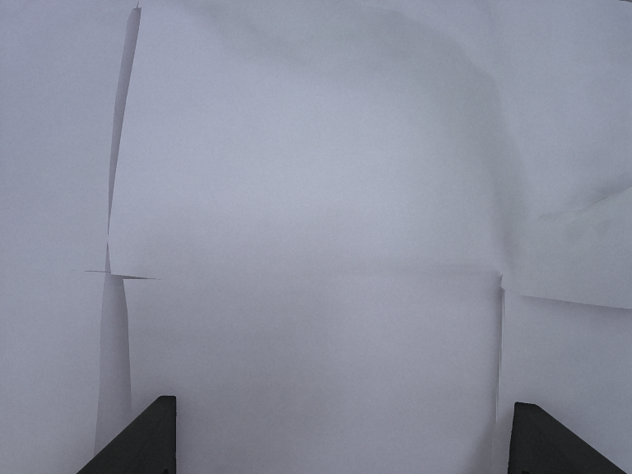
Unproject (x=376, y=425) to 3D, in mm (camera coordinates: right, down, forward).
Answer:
(12, 37, 108)

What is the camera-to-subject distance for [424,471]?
0.357 ft

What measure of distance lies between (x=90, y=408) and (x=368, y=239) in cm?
6.3

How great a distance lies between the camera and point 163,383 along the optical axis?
107mm

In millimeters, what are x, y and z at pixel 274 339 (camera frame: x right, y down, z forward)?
(-8, 20, 107)

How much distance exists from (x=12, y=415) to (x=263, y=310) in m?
0.058

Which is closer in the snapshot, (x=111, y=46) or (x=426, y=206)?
(x=426, y=206)

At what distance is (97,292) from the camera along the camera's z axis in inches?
4.32

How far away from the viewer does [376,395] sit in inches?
4.24

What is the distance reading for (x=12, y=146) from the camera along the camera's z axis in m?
0.128

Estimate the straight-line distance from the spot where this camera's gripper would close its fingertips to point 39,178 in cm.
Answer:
8.2

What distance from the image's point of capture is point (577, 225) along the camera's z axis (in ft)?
0.295

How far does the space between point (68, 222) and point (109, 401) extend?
1.48 inches

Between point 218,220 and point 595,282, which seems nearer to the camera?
point 595,282

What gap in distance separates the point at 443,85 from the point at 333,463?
3.01 inches

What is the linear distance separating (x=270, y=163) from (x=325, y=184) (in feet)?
0.041

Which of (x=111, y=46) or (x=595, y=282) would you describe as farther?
(x=111, y=46)

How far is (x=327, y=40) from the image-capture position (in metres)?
0.113

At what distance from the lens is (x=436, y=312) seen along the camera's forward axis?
0.106 m

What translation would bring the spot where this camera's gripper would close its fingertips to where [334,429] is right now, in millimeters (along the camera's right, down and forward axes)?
(-2, 1, -7)

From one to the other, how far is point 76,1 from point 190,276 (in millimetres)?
81

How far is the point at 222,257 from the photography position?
0.109 metres

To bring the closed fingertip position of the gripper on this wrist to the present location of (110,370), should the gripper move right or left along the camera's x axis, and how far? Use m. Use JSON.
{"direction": "left", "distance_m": 0.047}

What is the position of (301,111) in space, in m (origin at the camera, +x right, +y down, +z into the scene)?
(-0.003, -0.026, 0.115)
